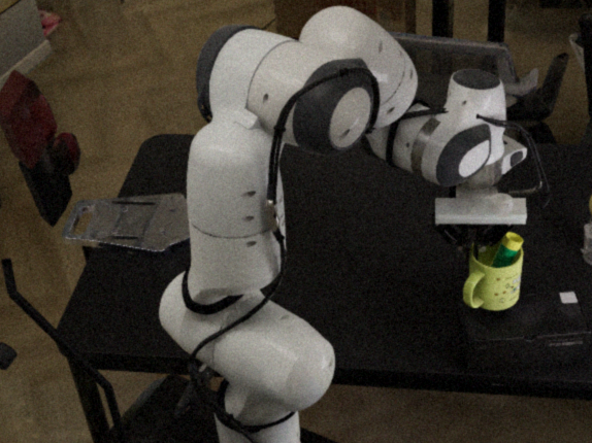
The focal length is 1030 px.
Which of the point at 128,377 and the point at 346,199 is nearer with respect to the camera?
the point at 346,199

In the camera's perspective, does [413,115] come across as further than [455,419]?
No

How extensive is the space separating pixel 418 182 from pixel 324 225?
0.765ft

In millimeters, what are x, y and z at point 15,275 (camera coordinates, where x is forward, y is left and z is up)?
(3159, 851, -164)

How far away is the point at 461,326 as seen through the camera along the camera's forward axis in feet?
5.866

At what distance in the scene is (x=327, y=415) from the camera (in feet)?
8.681

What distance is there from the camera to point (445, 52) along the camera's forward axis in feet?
8.275

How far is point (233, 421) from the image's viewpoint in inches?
51.79

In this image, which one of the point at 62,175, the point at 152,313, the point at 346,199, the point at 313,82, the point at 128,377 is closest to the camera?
the point at 313,82

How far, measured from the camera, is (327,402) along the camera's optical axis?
2.680 metres

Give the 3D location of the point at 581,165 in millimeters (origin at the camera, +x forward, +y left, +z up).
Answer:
(2168, -600, 118)

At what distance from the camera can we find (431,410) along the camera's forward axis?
8.636 ft

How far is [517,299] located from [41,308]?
1723mm

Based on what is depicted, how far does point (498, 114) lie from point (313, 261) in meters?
0.624

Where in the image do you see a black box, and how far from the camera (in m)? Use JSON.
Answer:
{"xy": [533, 313], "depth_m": 1.741}

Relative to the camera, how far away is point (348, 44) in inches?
45.77

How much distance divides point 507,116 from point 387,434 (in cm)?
83.8

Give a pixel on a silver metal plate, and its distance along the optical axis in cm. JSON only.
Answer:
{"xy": [145, 226], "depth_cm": 209.4}

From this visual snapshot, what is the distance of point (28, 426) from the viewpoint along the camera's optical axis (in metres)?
2.698
